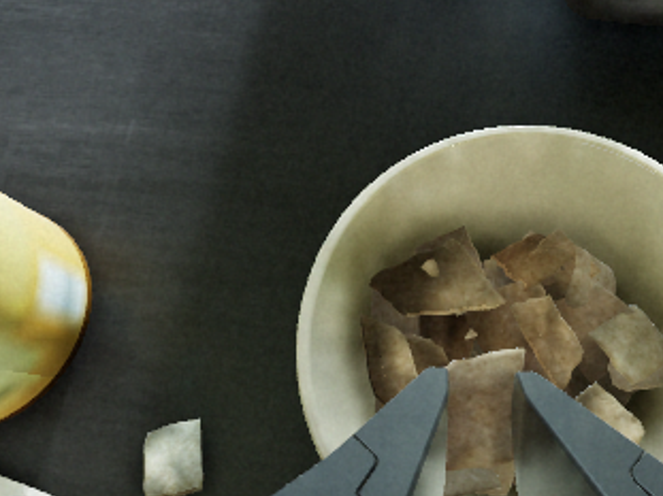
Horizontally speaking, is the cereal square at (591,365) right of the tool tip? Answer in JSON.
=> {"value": true}
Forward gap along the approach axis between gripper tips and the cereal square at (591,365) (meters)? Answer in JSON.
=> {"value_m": 0.050}
